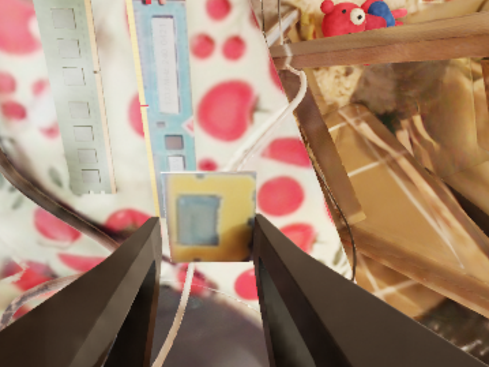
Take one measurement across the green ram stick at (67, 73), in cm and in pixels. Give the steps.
Physical span ≈ 2.8 cm
Opposite edges: (49, 77), (99, 67)
Span in the image = sqrt((99 - 49)^2 + (77 - 67)^2) = 51 px
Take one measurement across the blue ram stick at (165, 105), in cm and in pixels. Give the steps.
Physical span ≈ 2.9 cm
Opposite edges: (140, 109), (192, 102)
Span in the image = sqrt((192 - 140)^2 + (109 - 102)^2) = 52 px
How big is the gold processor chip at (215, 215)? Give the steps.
Physical span ≈ 3.0 cm
Opposite edges: (166, 217), (255, 215)
Span in the image = sqrt((255 - 166)^2 + (217 - 215)^2) = 89 px
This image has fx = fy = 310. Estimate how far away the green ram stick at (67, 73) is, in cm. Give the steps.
Distance from the camera = focal length * physical span / span in the image = 310 * 2.8 / 51 = 17.0 cm
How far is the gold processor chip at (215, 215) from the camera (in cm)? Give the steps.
Distance from the camera = focal length * physical span / span in the image = 310 * 3.0 / 89 = 10.4 cm
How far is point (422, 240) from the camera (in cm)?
63.7
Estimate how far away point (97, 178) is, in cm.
19.3
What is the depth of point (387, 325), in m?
0.049
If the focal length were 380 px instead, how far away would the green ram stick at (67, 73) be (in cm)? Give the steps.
Distance from the camera = focal length * physical span / span in the image = 380 * 2.8 / 51 = 20.9 cm
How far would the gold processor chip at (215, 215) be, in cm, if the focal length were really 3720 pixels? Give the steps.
Distance from the camera = focal length * physical span / span in the image = 3720 * 3.0 / 89 = 125.4 cm
